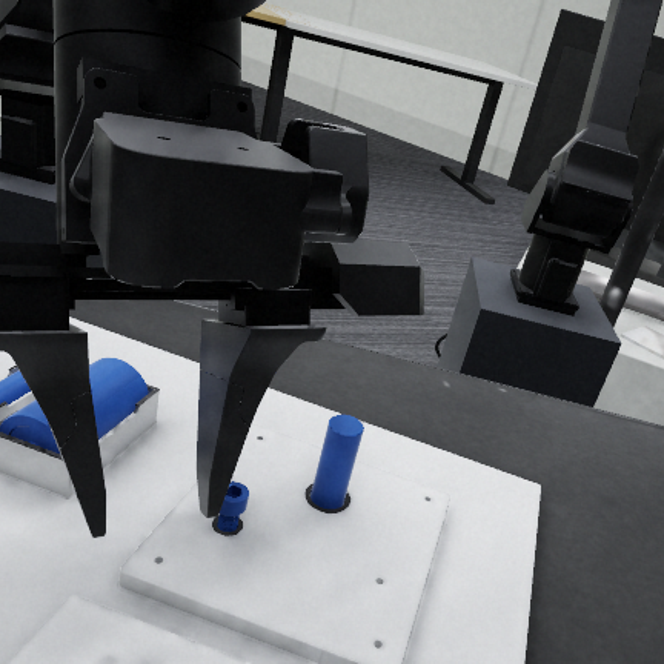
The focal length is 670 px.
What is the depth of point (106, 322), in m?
0.425
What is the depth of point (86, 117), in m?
0.185
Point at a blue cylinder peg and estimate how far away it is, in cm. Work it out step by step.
Pixel: (335, 489)
Edges: (325, 508), (348, 415)
Size in pixels = √((348 - 325)² + (508 - 415)²) = 96 px
True size ≈ 4.5 cm
Distance from the camera = focal length × true size / size in pixels = 670 × 4.5 / 96 = 31.4 cm
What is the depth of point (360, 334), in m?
2.133
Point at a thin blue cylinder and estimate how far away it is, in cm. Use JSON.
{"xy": [8, 386], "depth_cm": 31.4}
